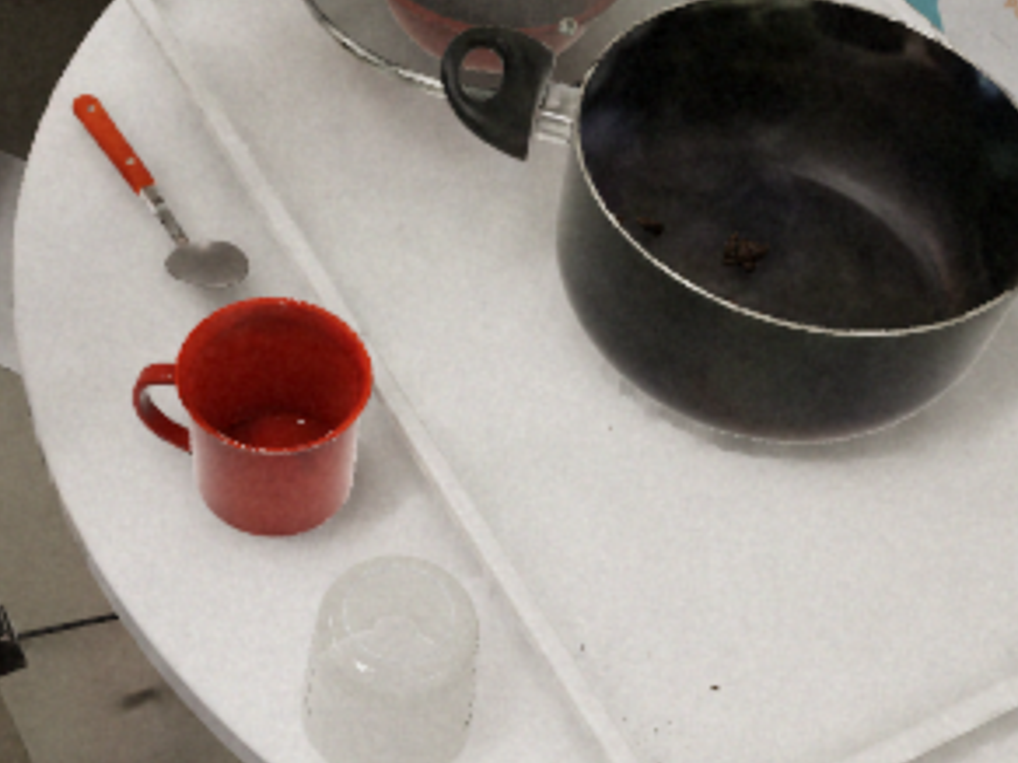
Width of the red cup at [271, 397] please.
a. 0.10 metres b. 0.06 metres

a.

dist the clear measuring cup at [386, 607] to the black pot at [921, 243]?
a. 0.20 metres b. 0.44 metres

b.

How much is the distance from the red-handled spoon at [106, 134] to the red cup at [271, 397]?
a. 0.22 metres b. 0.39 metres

a.

